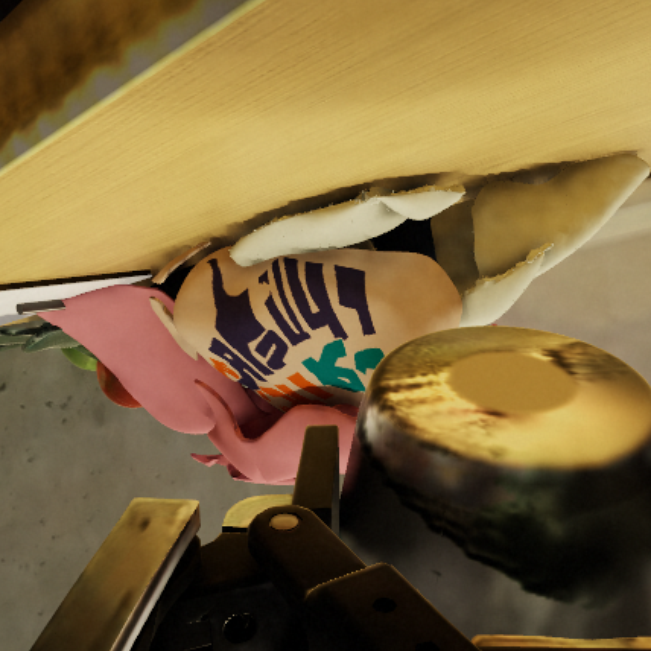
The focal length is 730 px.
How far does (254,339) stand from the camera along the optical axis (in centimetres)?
40.7

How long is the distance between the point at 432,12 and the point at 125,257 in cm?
31.1

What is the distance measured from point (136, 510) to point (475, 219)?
34.4cm

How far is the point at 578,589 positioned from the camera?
126 millimetres

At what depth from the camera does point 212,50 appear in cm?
15.3

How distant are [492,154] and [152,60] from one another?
0.224 meters

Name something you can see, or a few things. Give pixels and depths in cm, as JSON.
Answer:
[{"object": "white crumpled cloth", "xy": [523, 219], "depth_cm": 41.6}]

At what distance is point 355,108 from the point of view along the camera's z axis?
0.218 metres

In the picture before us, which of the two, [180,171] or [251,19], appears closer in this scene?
[251,19]

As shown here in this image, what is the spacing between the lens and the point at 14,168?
20.7cm

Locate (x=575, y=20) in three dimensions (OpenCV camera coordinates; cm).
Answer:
(6.3, -7.7, 18.0)

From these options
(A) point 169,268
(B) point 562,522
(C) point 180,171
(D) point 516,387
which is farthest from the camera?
(A) point 169,268

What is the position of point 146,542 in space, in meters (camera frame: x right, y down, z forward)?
(-0.026, 0.031, 0.106)

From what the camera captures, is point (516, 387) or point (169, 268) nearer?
point (516, 387)

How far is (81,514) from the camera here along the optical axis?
0.759 meters

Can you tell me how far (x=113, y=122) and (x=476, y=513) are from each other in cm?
13.0

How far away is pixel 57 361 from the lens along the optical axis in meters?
0.764

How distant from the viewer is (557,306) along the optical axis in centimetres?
62.2
